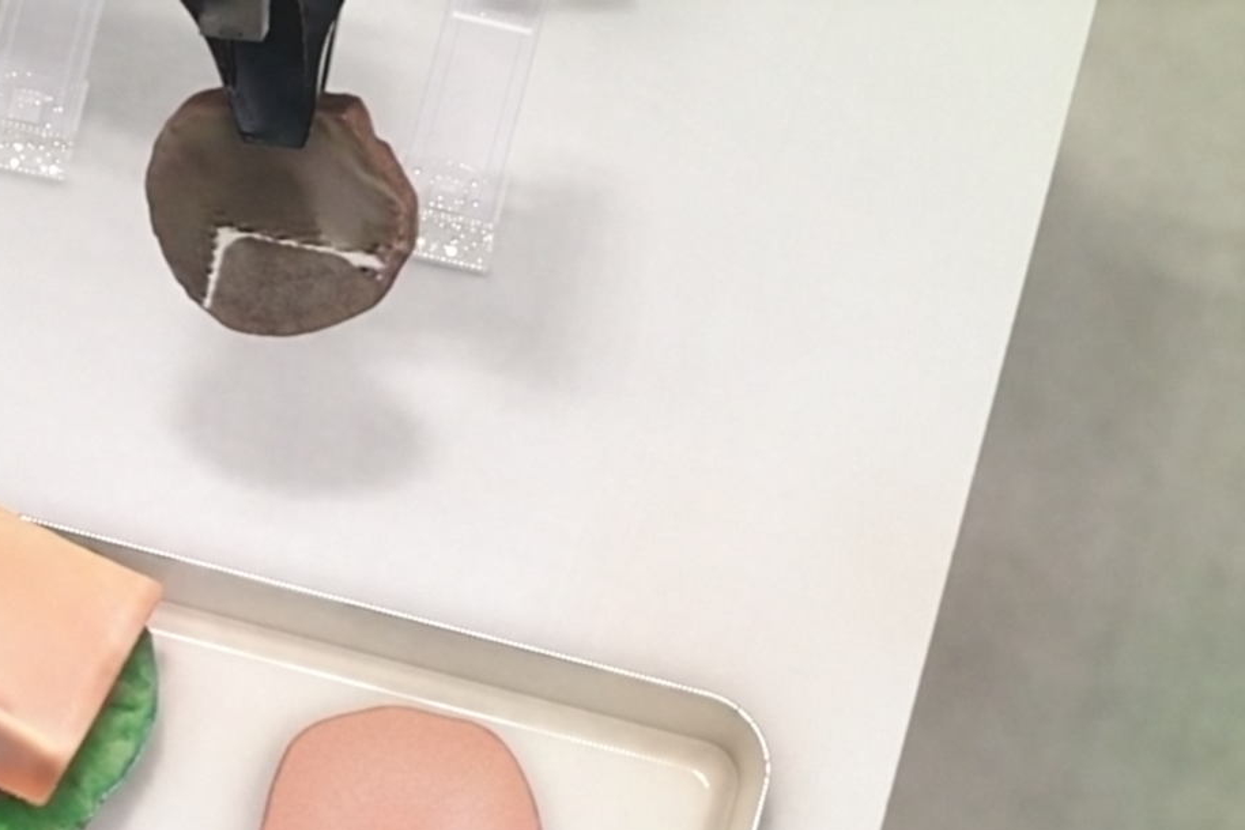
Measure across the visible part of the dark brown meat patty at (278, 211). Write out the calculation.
True size ≈ 8.8 cm
Edges: (148, 208), (418, 216)
Apparent size = sqrt((418 - 148)^2 + (216 - 208)^2) = 270 px
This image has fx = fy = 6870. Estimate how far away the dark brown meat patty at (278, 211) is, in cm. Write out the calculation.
Depth = focal length * true size / apparent size = 6870 * 8.8 / 270 = 223.9 cm
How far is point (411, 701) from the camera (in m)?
2.273
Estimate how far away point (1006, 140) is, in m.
2.345
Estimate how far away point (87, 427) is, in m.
2.309
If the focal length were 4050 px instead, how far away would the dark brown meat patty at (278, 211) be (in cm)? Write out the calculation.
Depth = focal length * true size / apparent size = 4050 * 8.8 / 270 = 132.0 cm
